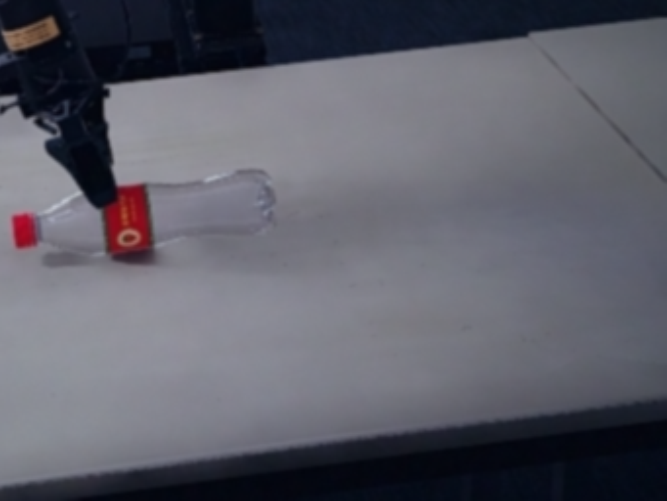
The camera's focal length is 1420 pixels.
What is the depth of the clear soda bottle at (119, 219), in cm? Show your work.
Physical size ≈ 21.6 cm
Opposite edges: (31, 230), (275, 200)
Apparent size = sqrt((275 - 31)^2 + (230 - 200)^2) = 246 px
Depth = focal length * physical size / apparent size = 1420 * 21.6 / 246 = 124.7 cm
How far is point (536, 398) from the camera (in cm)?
103.9
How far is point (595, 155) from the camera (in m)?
1.38
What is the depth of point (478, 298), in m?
1.16
